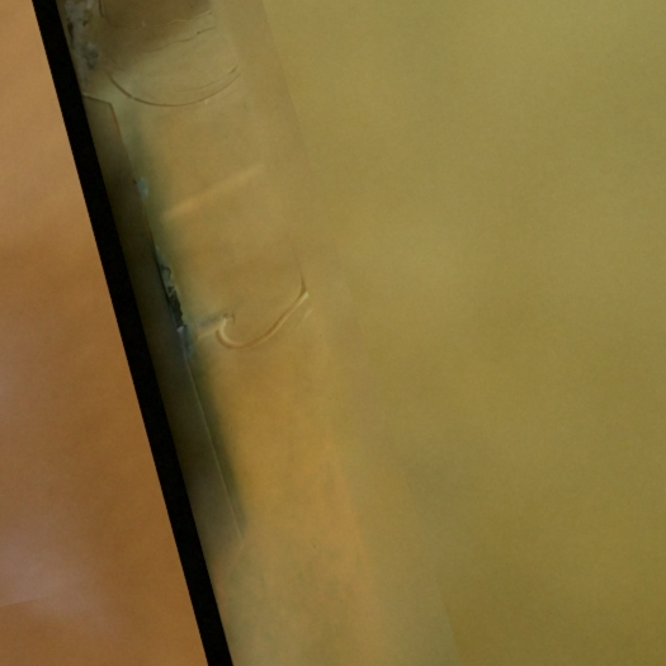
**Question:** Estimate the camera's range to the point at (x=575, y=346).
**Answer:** Estimated at 1.45 m.

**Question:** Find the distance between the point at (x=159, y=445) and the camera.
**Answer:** I'd say 2.03 m.

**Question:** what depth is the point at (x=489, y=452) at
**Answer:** Close to 1.56 m.

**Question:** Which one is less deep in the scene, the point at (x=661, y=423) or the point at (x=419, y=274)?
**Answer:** The nearer one is the point at (x=661, y=423).

